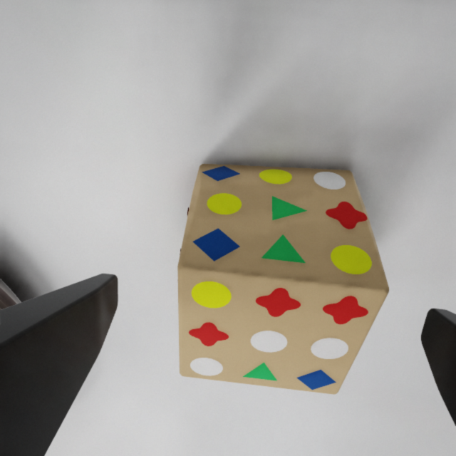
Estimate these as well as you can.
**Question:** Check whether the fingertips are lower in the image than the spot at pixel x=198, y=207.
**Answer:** Yes.

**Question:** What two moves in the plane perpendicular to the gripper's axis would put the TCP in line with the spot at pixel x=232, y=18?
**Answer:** Left 1.2 cm, up 7.8 cm.

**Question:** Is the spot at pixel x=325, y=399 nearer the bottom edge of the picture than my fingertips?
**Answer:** Yes.

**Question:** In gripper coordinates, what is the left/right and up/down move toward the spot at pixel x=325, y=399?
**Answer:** Right 4.4 cm, down 12.6 cm.

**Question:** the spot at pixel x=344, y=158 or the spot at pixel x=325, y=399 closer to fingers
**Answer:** The spot at pixel x=344, y=158.

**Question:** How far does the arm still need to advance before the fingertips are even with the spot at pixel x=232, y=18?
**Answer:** 3.0 cm.

